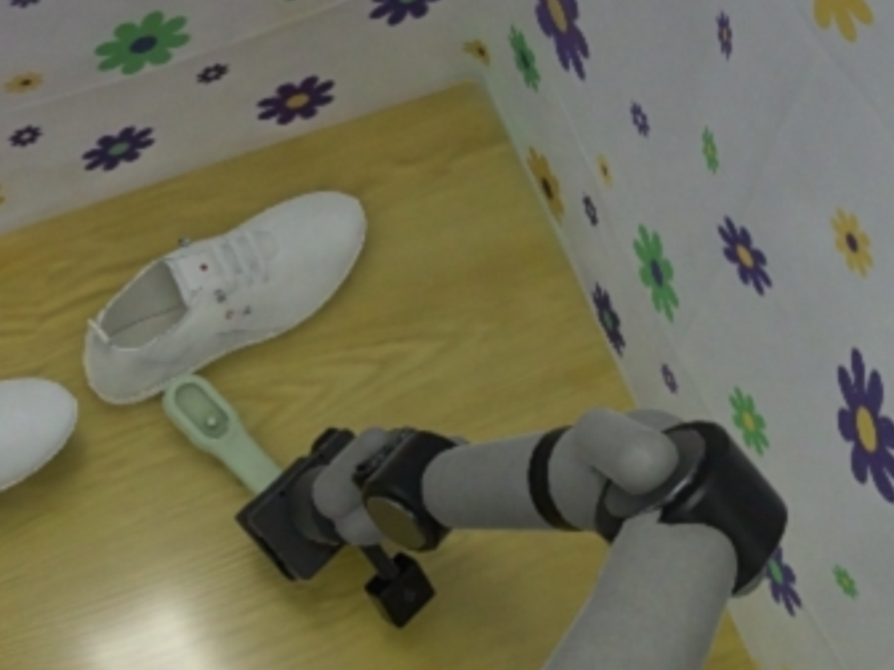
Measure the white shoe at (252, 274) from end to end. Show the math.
True size ≈ 25.7 cm
Endpoints: (82, 358), (364, 221)
Apparent size = √((364 - 82)² + (358 - 221)²) = 314 px
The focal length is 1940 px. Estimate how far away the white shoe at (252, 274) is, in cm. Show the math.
Distance = focal length × true size / apparent size = 1940 × 25.7 / 314 = 158.8 cm
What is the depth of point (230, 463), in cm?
151.1
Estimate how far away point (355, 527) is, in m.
1.36
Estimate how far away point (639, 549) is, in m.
0.99
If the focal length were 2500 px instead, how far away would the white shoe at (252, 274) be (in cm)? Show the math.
Distance = focal length × true size / apparent size = 2500 × 25.7 / 314 = 204.6 cm
